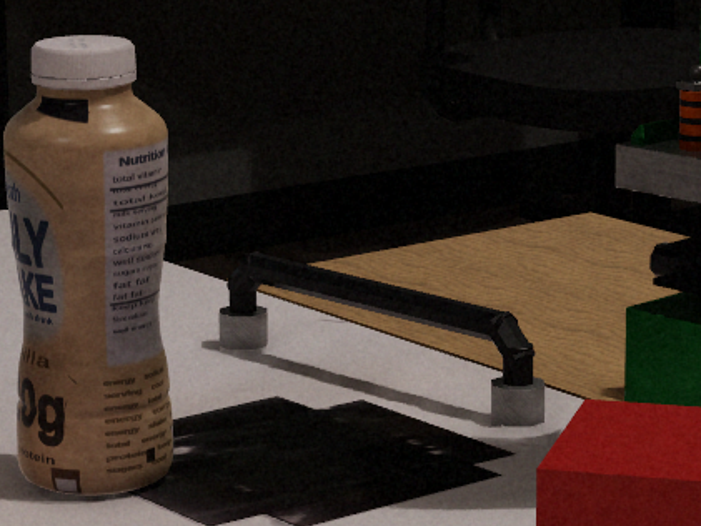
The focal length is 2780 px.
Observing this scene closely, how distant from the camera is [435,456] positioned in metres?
1.167

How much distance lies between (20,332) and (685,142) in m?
0.401

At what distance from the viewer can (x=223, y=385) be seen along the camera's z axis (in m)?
1.278

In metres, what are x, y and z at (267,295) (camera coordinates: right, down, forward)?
(-0.043, 0.017, 1.441)

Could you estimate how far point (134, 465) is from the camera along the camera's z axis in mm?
1115

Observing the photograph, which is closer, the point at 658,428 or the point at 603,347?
the point at 658,428

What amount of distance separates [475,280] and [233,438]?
11.93 inches

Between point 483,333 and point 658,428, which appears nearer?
point 658,428

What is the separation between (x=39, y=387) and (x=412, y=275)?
1.321ft

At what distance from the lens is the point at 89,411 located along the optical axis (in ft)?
3.626

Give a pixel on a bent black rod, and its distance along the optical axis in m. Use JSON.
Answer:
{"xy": [235, 328], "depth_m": 1.332}

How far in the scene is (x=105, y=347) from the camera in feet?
3.620

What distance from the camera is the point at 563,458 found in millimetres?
929

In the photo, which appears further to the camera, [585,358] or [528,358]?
[585,358]

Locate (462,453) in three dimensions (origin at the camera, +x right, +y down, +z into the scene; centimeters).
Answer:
(4.7, 8.0, 117.2)

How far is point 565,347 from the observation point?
1.336m

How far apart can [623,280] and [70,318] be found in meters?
0.444

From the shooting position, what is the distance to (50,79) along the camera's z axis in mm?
1088
